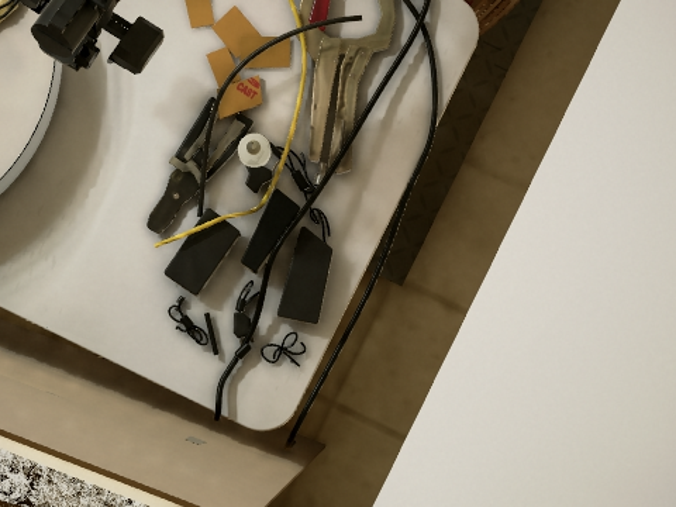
Depth reading at the white glue bottle at <255, 159>, in feet?
~14.6 ft.
What's the depth to the flat tan-orange block at <231, 100>, in feet?
~14.8 ft.
Say the depth of the long black cable at <317, 192>. Use feet.
~14.6 ft.
point <552, 44> vs point <95, 24>, which is further away
Point <552, 44>.
Compared with point <410, 179>, is point <369, 403> farther from the camera? Reply YES or NO.
YES.
depth from camera for point <68, 154>
Use feet.
~14.8 ft.
how far away is point <285, 24> from the camera in this shot
Use feet.
~14.8 ft.
